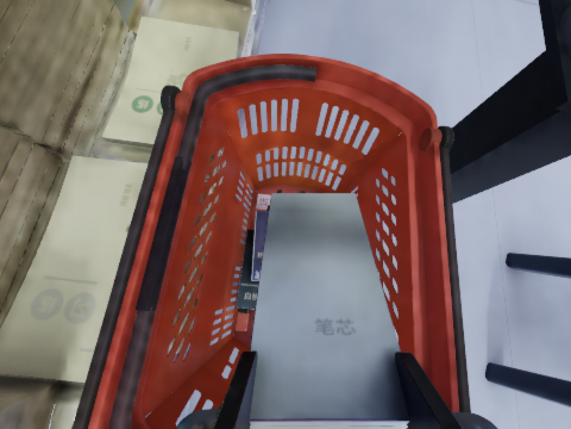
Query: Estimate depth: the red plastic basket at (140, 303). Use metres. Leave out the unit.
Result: 0.236
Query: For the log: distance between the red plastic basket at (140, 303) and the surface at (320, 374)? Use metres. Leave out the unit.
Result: 0.200
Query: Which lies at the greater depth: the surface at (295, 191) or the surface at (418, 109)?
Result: surface at (295, 191)
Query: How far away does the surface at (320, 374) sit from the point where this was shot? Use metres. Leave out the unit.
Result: 0.101
